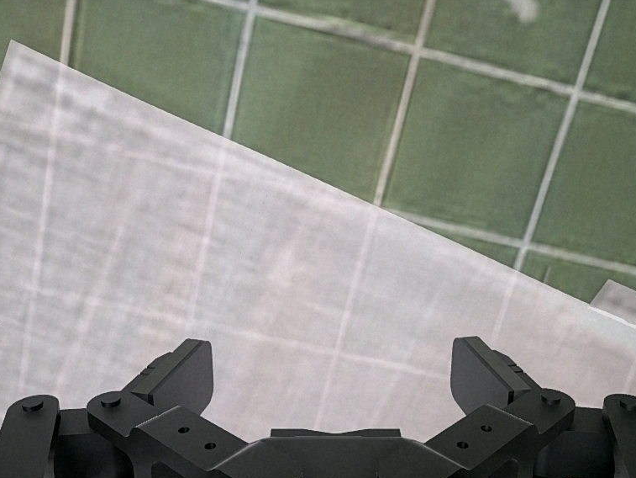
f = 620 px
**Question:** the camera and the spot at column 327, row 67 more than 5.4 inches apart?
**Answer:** yes

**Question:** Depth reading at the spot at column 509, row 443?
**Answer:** around 5.3 inches

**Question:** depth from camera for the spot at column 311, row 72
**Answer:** around 7.3 inches

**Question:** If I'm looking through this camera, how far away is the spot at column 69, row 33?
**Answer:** around 7.1 inches

